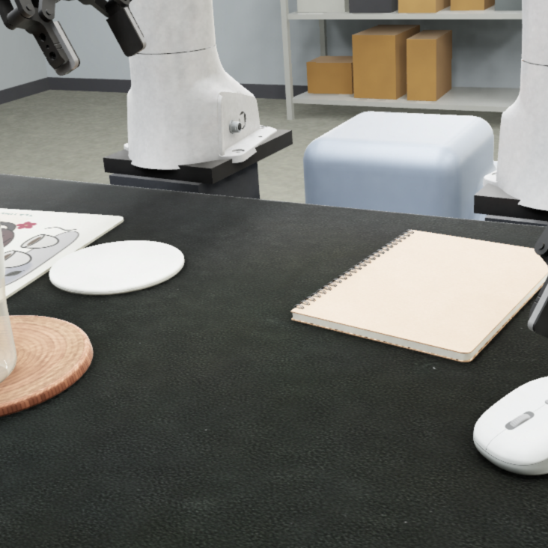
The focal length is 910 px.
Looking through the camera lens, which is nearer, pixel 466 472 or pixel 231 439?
pixel 466 472

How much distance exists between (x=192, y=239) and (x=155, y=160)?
24.4 centimetres

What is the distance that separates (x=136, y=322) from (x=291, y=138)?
58.3cm

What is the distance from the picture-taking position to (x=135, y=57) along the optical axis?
1109 mm

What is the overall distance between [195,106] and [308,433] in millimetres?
633

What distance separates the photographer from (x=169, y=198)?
3.477 ft

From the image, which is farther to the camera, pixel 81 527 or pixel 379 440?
pixel 379 440

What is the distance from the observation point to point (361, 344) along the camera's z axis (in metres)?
0.682

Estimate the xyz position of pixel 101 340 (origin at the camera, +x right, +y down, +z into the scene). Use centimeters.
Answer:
(-13.6, 5.2, 71.8)

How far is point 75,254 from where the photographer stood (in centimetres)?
88.5

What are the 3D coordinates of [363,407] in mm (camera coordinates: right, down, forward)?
(59, 88, 598)

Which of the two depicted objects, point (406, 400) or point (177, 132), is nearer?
point (406, 400)

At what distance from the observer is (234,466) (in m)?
0.545

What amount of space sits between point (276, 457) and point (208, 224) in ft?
1.466

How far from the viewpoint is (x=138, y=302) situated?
2.564ft

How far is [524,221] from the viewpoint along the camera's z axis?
0.917 metres

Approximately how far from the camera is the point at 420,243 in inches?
33.35
